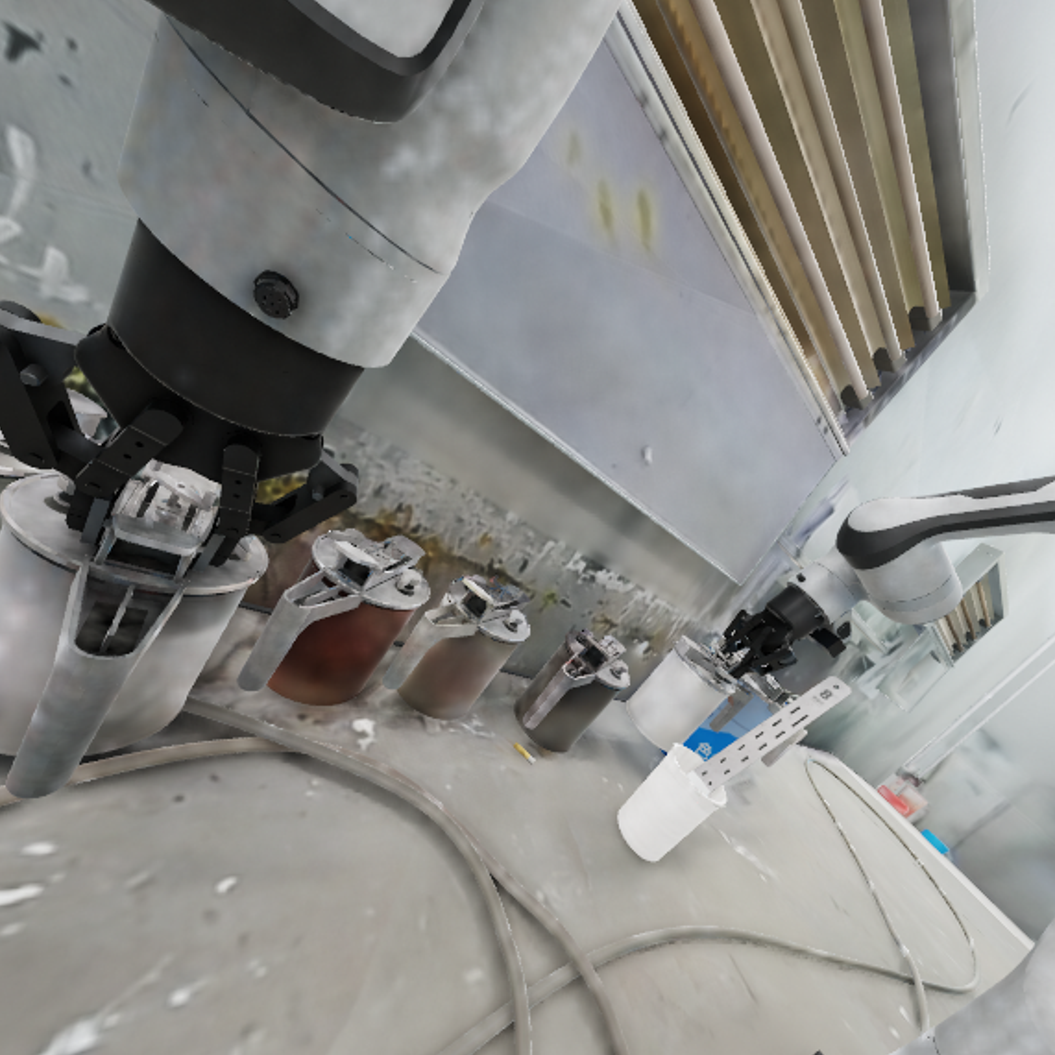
- What's the grasp width for the dark grey paint can at (568, 686)?
- 10.2 cm
- In this picture, how far from the camera is the grey mixing ruler?
- 57.0 cm
- The dark grey paint can at (568, 686): how long?
- 18.0 cm
- Checking: how far is the dark grey paint can at (568, 686) from the grey mixing ruler at (817, 703)?
- 35.0 cm
